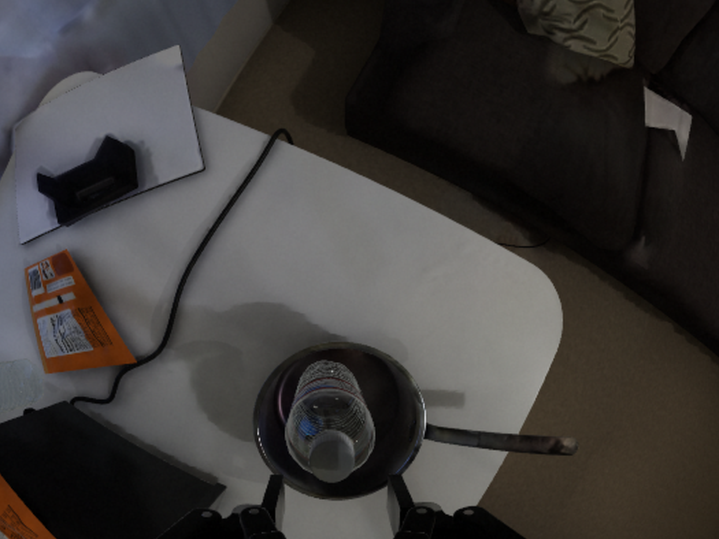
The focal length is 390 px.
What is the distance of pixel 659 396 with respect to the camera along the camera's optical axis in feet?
4.015

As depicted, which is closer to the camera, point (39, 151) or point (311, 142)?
point (39, 151)

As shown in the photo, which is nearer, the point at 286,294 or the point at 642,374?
the point at 286,294

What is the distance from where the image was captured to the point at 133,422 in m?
0.381

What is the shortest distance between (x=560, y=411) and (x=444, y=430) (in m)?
1.123

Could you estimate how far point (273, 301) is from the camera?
1.329 feet

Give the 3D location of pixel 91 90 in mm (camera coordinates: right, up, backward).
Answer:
(-363, 248, -399)

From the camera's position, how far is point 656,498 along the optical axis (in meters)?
1.196

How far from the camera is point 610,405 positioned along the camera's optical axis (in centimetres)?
120.1

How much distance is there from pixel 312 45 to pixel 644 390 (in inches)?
72.11

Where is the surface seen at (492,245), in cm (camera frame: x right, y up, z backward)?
(15.3, 2.7, -42.9)

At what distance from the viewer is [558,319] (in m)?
0.429

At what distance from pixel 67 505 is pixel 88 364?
19.7cm

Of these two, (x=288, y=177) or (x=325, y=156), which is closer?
(x=288, y=177)

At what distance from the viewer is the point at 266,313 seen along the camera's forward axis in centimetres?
40.4

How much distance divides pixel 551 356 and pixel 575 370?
973 mm

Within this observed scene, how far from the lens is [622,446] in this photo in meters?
1.195

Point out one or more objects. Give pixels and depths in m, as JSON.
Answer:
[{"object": "black bracket", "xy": [118, 171], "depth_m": 0.375}, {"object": "white board", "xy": [148, 125], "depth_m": 0.402}]
